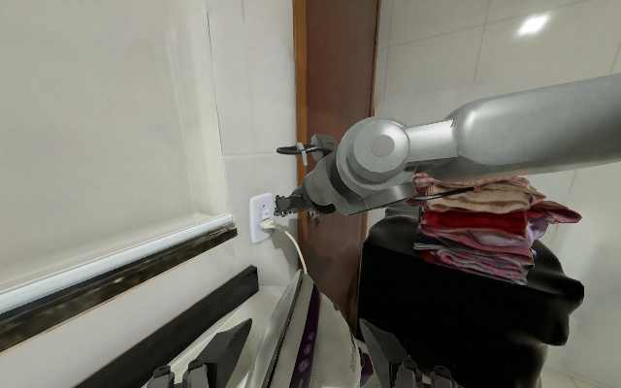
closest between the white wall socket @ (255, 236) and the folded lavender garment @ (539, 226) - the folded lavender garment
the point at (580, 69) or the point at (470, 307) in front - the point at (470, 307)
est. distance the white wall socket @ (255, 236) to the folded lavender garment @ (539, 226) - 521 millimetres
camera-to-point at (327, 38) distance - 669 millimetres
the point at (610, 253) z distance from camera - 894 millimetres
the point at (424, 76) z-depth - 1103 millimetres
